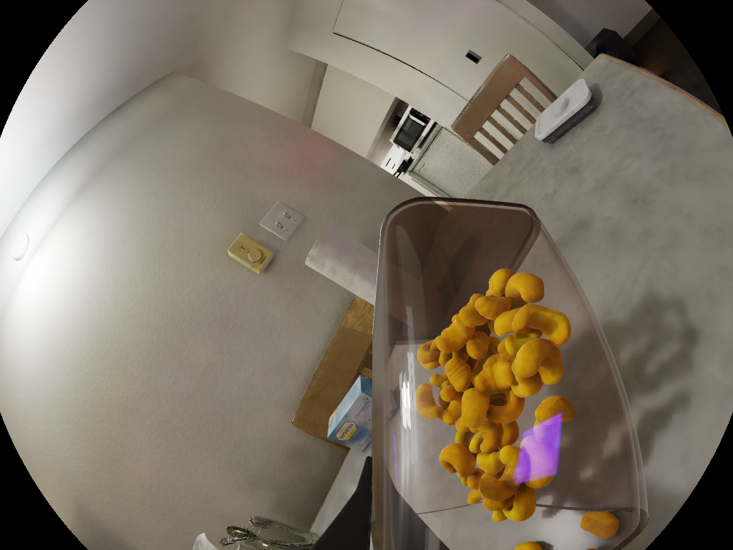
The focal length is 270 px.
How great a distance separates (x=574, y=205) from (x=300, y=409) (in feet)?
2.218

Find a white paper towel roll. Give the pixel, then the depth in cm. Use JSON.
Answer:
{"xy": [323, 257], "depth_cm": 47.7}

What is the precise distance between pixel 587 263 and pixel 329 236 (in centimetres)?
41.2

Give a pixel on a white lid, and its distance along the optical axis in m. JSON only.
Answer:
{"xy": [563, 106], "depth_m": 0.334}

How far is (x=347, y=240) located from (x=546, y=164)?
16.32 inches

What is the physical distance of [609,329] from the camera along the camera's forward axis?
6.48 inches

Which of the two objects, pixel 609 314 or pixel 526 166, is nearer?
pixel 609 314

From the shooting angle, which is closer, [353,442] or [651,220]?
[651,220]

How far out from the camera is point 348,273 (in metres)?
0.483

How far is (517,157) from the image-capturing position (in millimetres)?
537

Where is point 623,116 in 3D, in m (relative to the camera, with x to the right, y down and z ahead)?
(0.373, -0.230, 0.212)

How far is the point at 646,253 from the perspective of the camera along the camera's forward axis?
149mm

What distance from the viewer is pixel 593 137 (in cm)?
27.9

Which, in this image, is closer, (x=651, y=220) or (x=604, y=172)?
(x=651, y=220)

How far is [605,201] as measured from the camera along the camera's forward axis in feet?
0.739

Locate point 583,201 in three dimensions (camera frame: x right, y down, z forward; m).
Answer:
(0.287, -0.097, 0.266)

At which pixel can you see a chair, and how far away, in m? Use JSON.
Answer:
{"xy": [511, 67], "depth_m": 0.645}

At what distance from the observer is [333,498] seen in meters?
0.420

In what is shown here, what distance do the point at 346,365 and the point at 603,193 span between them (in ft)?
2.116

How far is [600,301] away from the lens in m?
0.187
